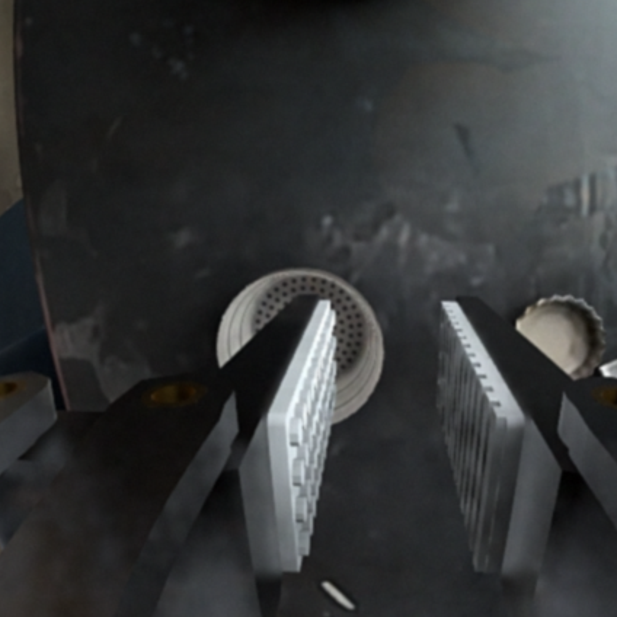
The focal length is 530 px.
### what is distance of the point at 480,416 to the camera
(A) 2.9 cm
(B) 6.1 cm
(B)

### Farther one, the point at 370,504 or the point at 536,214?
(A) the point at 370,504
(B) the point at 536,214
(A)

### how far apart the point at 95,358 and the point at 428,109
(A) 12.2 cm
(B) 19.4 cm
(C) 30.7 cm
(A)

### Give me the depth of the point at 109,162.
(A) 14.5 cm
(B) 6.8 cm
(A)

